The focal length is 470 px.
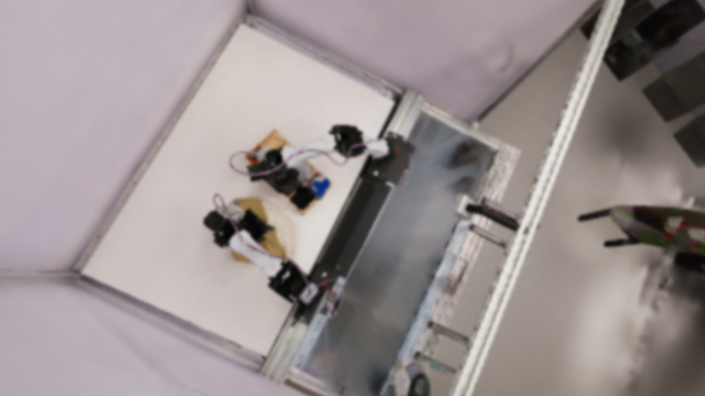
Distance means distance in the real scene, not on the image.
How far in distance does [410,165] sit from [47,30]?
1240 mm

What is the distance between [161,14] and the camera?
1460mm

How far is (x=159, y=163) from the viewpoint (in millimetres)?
1820

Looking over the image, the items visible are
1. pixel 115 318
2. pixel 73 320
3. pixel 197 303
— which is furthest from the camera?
pixel 197 303

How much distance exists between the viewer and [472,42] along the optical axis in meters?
1.454

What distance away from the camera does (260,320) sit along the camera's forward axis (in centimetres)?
175.2

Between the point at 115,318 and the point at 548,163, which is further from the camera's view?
the point at 115,318

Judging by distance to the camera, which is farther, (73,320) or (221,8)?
(221,8)

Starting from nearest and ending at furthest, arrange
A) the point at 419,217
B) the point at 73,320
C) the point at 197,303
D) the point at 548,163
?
the point at 548,163 → the point at 73,320 → the point at 197,303 → the point at 419,217

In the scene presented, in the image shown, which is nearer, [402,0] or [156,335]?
[402,0]

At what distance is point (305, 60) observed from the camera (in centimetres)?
193.7

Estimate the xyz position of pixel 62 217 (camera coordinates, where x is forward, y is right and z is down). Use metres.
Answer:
(1.545, -0.890, 0.058)

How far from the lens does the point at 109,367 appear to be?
1.149 m

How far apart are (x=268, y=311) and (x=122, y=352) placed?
0.549 meters

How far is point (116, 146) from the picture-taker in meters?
1.622

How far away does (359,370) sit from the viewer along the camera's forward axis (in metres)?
1.748

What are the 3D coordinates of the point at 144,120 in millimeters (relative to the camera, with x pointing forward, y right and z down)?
(1703, -718, -273)

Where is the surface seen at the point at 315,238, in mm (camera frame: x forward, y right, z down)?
(1817, -137, 151)

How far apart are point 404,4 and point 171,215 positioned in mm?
1117

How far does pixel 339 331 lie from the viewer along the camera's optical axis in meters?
1.766

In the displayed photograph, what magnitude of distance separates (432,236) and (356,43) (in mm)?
817

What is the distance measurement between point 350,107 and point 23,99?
1.088m

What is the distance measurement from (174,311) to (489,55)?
54.74 inches
